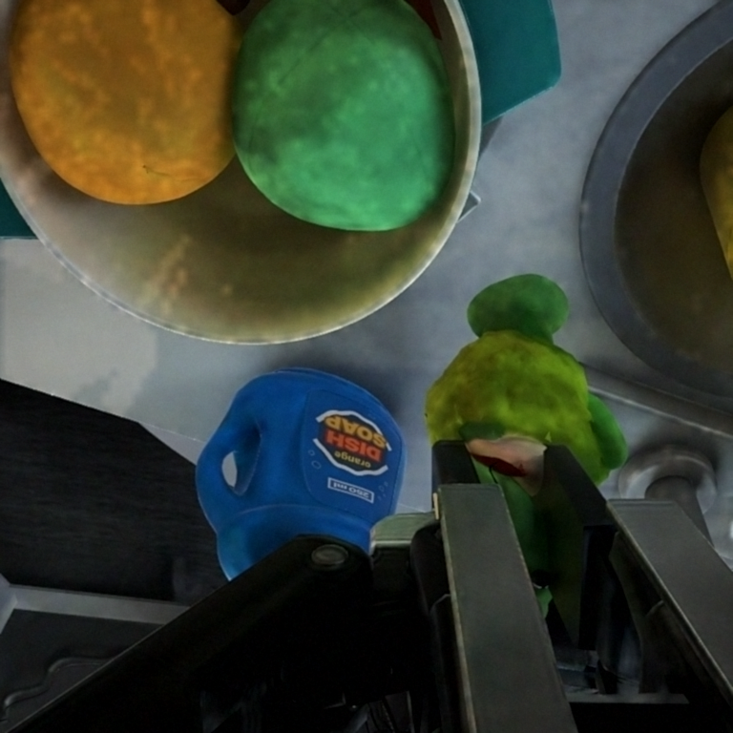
[request] The green toy located at (322, 88) is how far from the camera? Roughly is fine.
[reply] About 20 cm
[request] Give me the depth of the spot at (599, 488). Roughly is fine.
[reply] About 35 cm
[request] Which would the camera see as farther away: the spot at (596, 334) or the spot at (211, 73)?
[reply] The spot at (596, 334)
[request] How far is the spot at (604, 85) from where the picture was taken? Roughly is fine.
[reply] About 28 cm
[request] Find the depth of the spot at (271, 332). Roughly is fine.
[reply] About 24 cm
